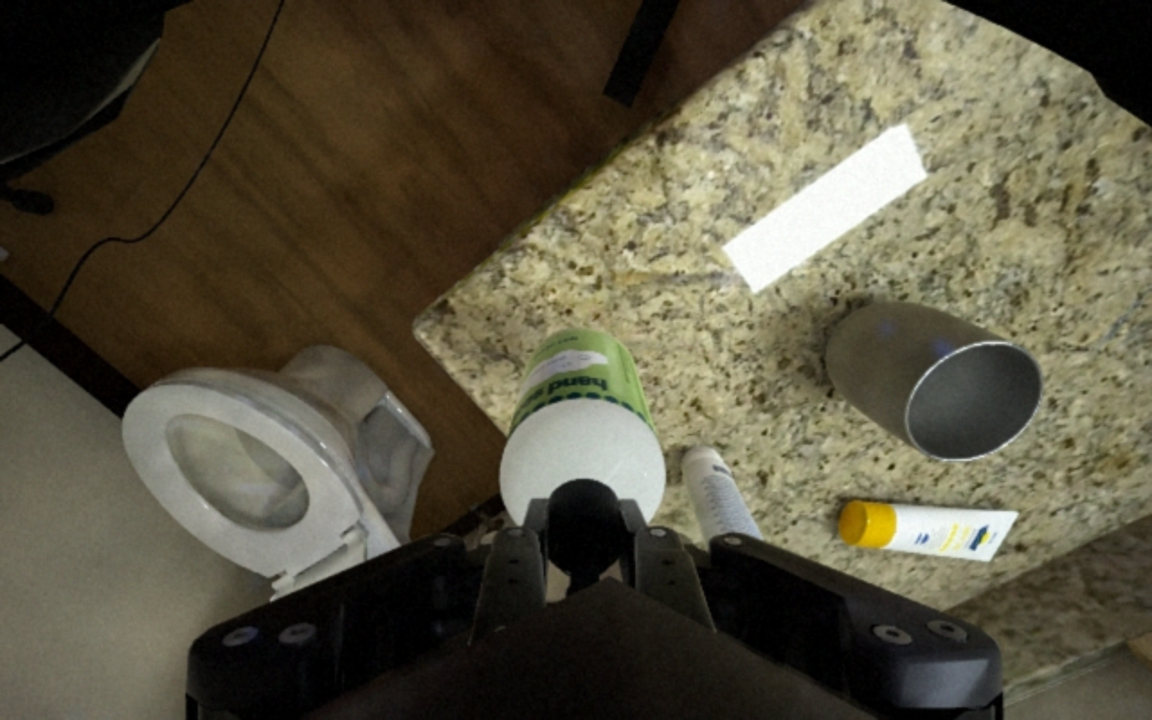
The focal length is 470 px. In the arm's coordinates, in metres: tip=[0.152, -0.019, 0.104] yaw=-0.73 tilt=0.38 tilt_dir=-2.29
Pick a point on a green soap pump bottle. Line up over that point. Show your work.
Green soap pump bottle: pixel (566, 378)
Where the gripper would land: (579, 379)
Error right in the image ≈ -0.007 m
Error up in the image ≈ 0.037 m
Image right, in the arm's axes = (cos(yaw), sin(yaw)) = (cos(-0.73), sin(-0.73)) = (0.745, -0.667)
Image up, in the arm's axes = (-sin(yaw), cos(yaw)) = (0.667, 0.745)
Move = error right × image right + error up × image up = -0.007 × (0.745, -0.667) + 0.037 × (0.667, 0.745) = (0.019, 0.032) m
Target = tip + move = (0.152, -0.019) + (0.019, 0.032) = (0.171, 0.013) m
Length of the move = √(0.019² + 0.032²) = 0.037 m
Lined up before moving (within 0.02 m)? 0.037 ≥ 0.02, so no
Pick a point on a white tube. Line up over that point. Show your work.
White tube: pixel (953, 526)
Where the gripper would land: (579, 379)
Error right in the image ≈ 0.335 m
Error up in the image ≈ -0.172 m
Image right, in the arm's axes = (cos(yaw), sin(yaw)) = (cos(-0.73), sin(-0.73)) = (0.745, -0.667)
Image up, in the arm's axes = (-sin(yaw), cos(yaw)) = (0.667, 0.745)
Move = error right × image right + error up × image up = 0.335 × (0.745, -0.667) + (-0.172) × (0.667, 0.745) = (0.135, -0.352) m
Target = tip + move = (0.152, -0.019) + (0.135, -0.352) = (0.287, -0.371) m
Length of the move = √(0.135² + (-0.352)²) = 0.377 m
Lined up before moving (within 0.02 m)? 0.377 ≥ 0.02, so no
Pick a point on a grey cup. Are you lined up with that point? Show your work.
Grey cup: pixel (909, 368)
Where the gripper would land: (579, 379)
Error right in the image ≈ 0.195 m
Error up in the image ≈ 0.013 m
Image right, in the arm's axes = (cos(yaw), sin(yaw)) = (cos(-0.73), sin(-0.73)) = (0.745, -0.667)
Image up, in the arm's axes = (-sin(yaw), cos(yaw)) = (0.667, 0.745)
Move = error right × image right + error up × image up = 0.195 × (0.745, -0.667) + 0.013 × (0.667, 0.745) = (0.154, -0.120) m
Target = tip + move = (0.152, -0.019) + (0.154, -0.120) = (0.306, -0.139) m
Length of the move = √(0.154² + (-0.120)²) = 0.195 m
Lined up (within 0.02 m)? 0.195 ≥ 0.02, so no
